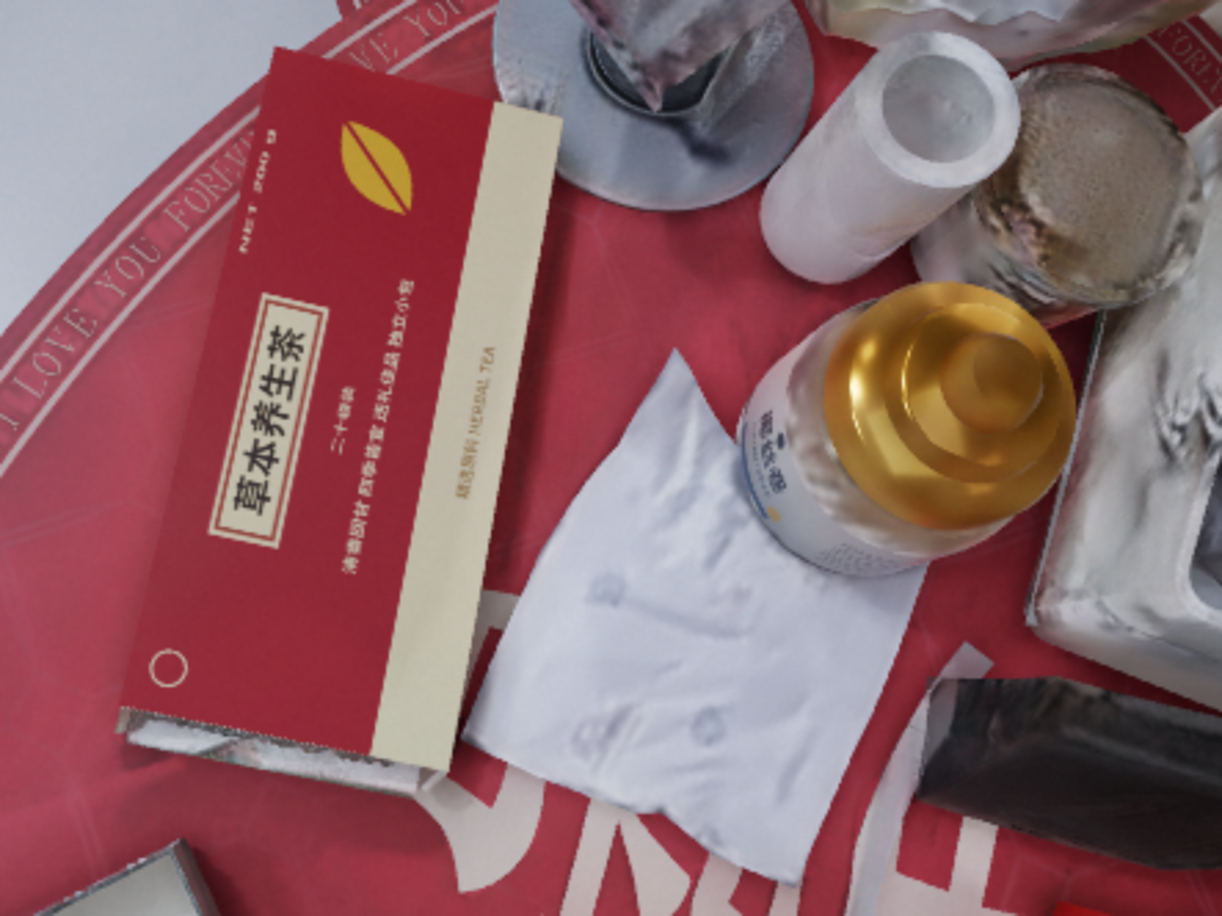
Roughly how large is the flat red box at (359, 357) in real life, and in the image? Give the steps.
Physical span ≈ 29.3 cm
Endpoints: (277, 772), (415, 80)
Apparent span = √((415 − 277)² + (772 − 80)²) = 706 px
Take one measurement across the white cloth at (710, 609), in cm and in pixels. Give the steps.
Physical span ≈ 15.5 cm
Endpoints: (551, 538), (882, 686)
Apparent span = √((882 − 551)² + (686 − 538)²) = 363 px
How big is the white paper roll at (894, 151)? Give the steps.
Physical span ≈ 11.6 cm
Endpoints: (782, 264), (991, 55)
Apparent span = √((991 − 782)² + (264 − 55)²) = 296 px
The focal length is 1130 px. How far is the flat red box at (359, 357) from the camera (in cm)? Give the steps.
Depth = focal length × physical span / apparent span = 1130 × 29.3 / 706 = 46.9 cm
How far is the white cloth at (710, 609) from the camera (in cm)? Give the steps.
Depth = focal length × physical span / apparent span = 1130 × 15.5 / 363 = 48.3 cm
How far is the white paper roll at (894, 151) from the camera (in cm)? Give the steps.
Depth = focal length × physical span / apparent span = 1130 × 11.6 / 296 = 44.3 cm
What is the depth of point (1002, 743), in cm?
40.9
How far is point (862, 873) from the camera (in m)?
0.467
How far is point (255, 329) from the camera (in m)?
0.453
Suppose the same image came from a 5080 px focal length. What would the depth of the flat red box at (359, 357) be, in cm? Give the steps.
Depth = focal length × physical span / apparent span = 5080 × 29.3 / 706 = 210.8 cm
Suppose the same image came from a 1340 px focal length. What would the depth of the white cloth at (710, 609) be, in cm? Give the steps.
Depth = focal length × physical span / apparent span = 1340 × 15.5 / 363 = 57.2 cm
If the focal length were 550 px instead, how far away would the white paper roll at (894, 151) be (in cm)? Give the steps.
Depth = focal length × physical span / apparent span = 550 × 11.6 / 296 = 21.6 cm
